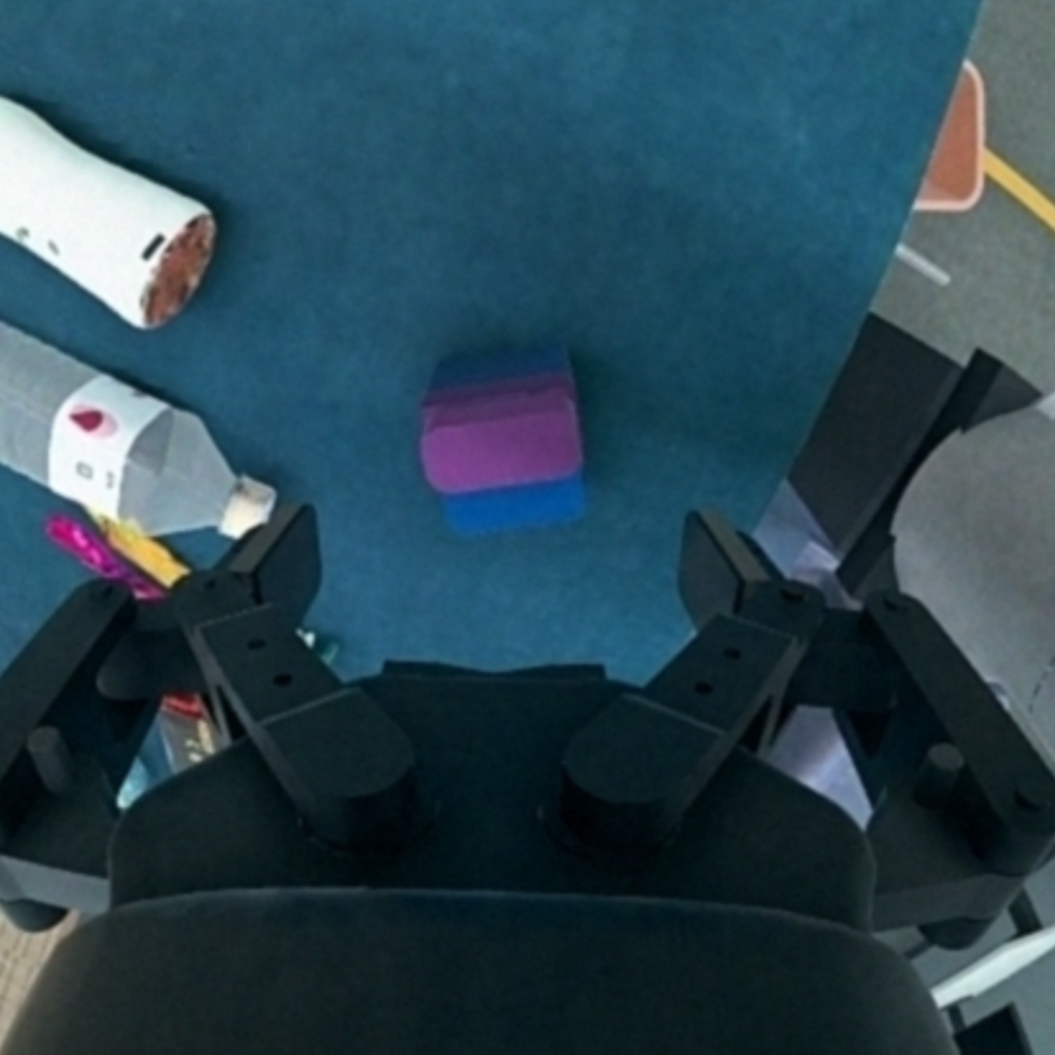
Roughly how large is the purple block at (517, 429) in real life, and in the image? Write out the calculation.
Physical size: about 6.3 cm
Edge pixels: (419, 444), (579, 421)
Size in pixels = sqrt((579 - 419)^2 + (444 - 421)^2) = 162 px
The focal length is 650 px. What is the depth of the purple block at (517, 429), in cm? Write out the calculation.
Depth = focal length * physical size / size in pixels = 650 * 6.3 / 162 = 25.3 cm
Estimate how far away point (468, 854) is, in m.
0.053
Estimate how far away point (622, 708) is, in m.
0.064
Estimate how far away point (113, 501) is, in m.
0.282
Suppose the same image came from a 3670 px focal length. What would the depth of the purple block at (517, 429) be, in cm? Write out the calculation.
Depth = focal length * physical size / size in pixels = 3670 * 6.3 / 162 = 142.7 cm
